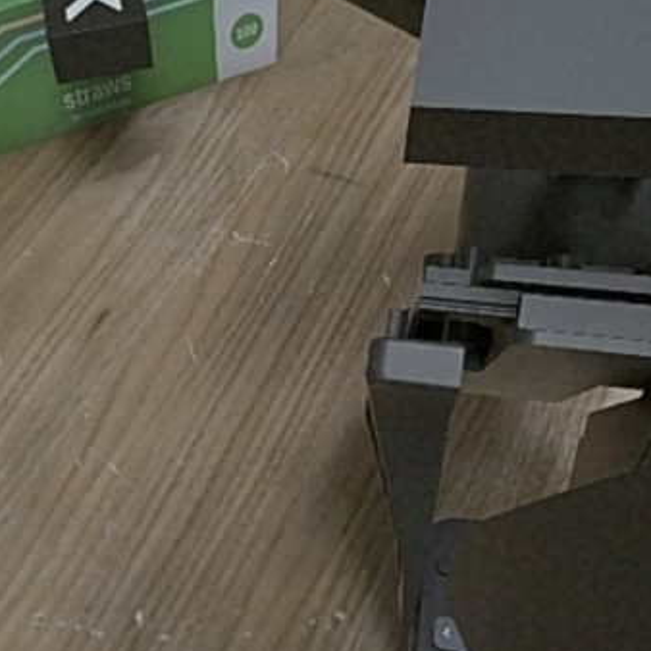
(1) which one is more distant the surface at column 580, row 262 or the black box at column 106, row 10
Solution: the black box at column 106, row 10
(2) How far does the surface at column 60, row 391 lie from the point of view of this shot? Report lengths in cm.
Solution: about 35.2 cm
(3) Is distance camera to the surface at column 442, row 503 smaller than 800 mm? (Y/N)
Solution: Y
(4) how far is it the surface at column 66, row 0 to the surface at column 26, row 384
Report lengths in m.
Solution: about 0.165 m
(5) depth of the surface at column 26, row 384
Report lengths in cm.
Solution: about 35.4 cm
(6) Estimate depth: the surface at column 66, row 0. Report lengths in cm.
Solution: about 37.3 cm
